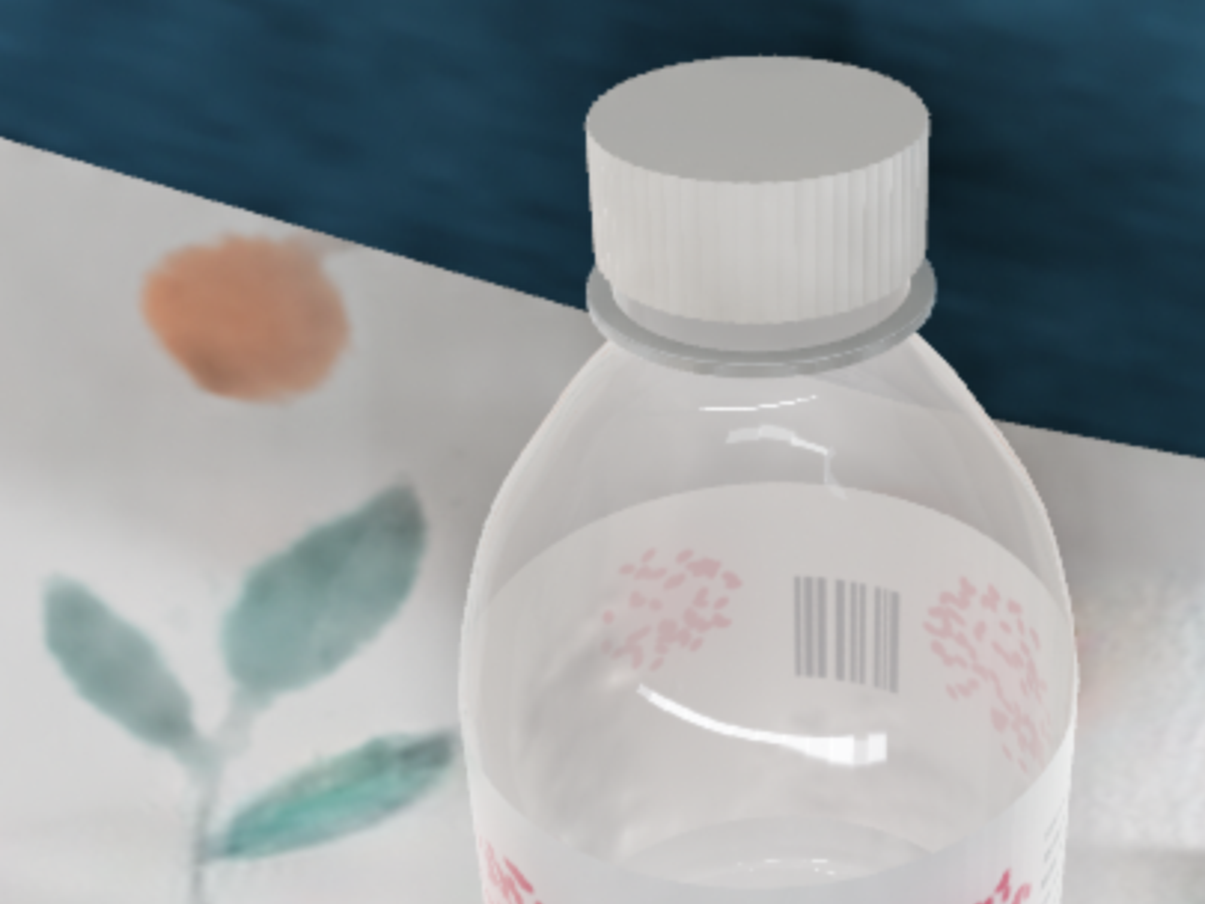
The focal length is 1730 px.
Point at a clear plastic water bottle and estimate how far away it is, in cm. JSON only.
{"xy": [822, 863], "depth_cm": 15.4}
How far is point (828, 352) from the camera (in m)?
0.15
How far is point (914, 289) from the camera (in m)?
0.16
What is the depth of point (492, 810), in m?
0.17
